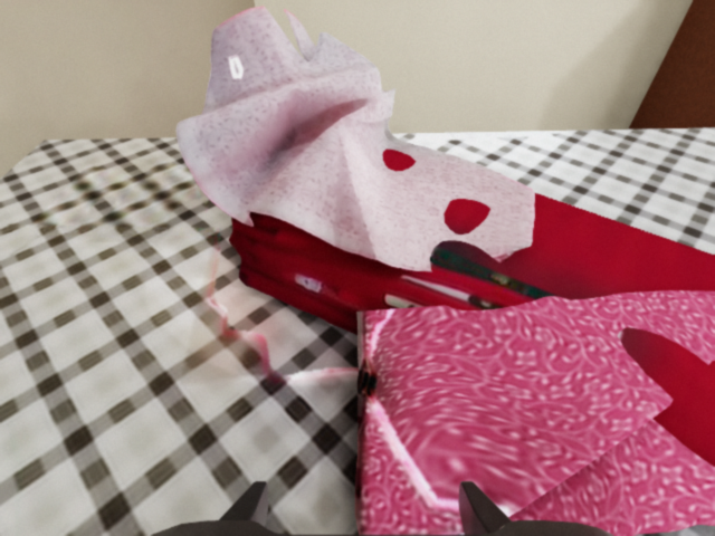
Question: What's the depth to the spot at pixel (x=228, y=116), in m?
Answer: The camera is 0.23 meters from the spot at pixel (x=228, y=116).

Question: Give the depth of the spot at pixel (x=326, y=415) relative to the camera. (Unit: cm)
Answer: It's roughly 19 centimeters from the lens.

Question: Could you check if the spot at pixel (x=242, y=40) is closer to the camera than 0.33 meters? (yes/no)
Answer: yes

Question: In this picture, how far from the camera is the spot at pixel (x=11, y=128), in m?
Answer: 0.38 meters, roughly.

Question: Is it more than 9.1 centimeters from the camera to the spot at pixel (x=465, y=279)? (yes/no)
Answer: yes

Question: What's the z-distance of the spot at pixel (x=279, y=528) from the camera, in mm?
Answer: About 158 millimeters.

